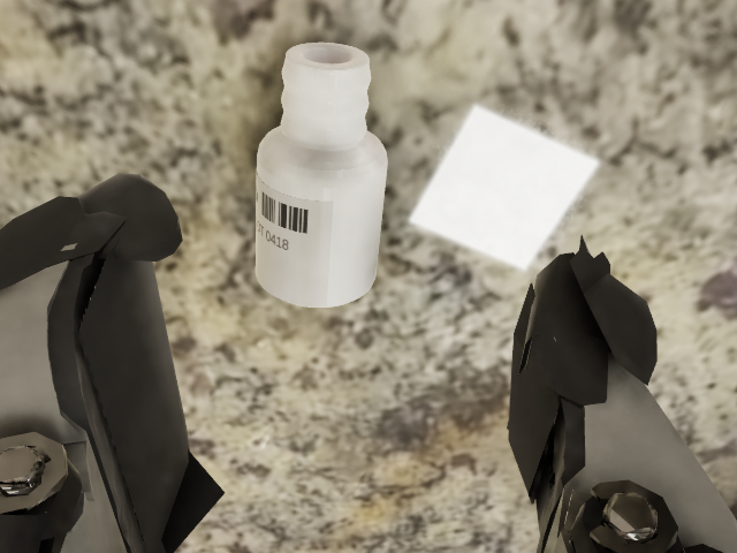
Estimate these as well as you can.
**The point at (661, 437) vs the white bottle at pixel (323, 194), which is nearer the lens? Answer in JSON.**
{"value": "point at (661, 437)"}

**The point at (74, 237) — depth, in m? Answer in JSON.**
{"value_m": 0.091}

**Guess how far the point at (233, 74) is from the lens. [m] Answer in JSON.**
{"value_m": 0.209}

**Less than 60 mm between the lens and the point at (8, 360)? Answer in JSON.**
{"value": false}

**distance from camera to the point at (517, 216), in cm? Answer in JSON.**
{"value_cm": 23.1}

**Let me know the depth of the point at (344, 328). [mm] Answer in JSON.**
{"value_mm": 252}

